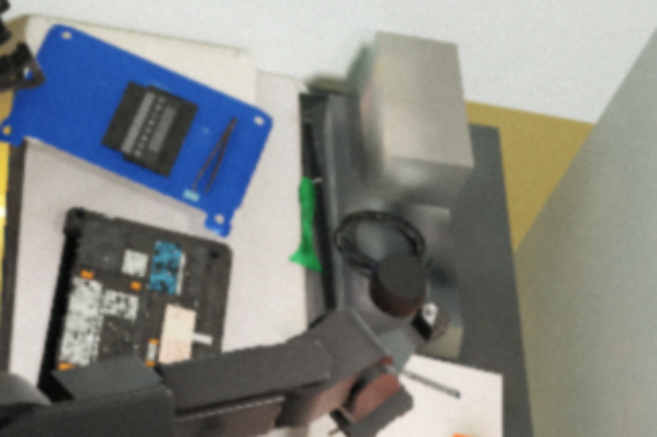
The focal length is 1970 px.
| required jaw opening for the black laptop component near [149, 145] (centimetres) | 8 |
| the black laptop component near [149, 145]–the white laptop near [226, 76] distance (centimetres) | 15 |
| grip width for the grey box near [411, 129] (centimetres) | 12 |
| longest extent of the grey box near [411, 129] (centimetres) | 19 |
| the black laptop component near [149, 145] distance to camera (centimetres) | 209 |
